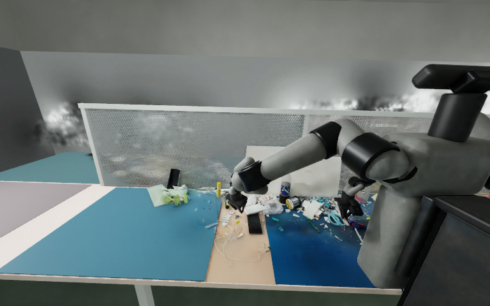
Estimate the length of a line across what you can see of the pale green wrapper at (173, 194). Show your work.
Physical span ~ 22.9 cm
Endpoints: (150, 195), (186, 194)
Span in the image = sqrt((186 - 150)**2 + (195 - 194)**2) = 36 px
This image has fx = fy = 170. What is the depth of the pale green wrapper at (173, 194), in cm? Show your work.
Depth = focal length * physical span / span in the image = 170 * 22.9 / 36 = 108.1 cm
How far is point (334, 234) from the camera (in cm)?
87.3
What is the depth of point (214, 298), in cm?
125.0
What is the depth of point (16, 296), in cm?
123.3
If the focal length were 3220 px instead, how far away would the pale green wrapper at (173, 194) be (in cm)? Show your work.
Depth = focal length * physical span / span in the image = 3220 * 22.9 / 36 = 2048.3 cm
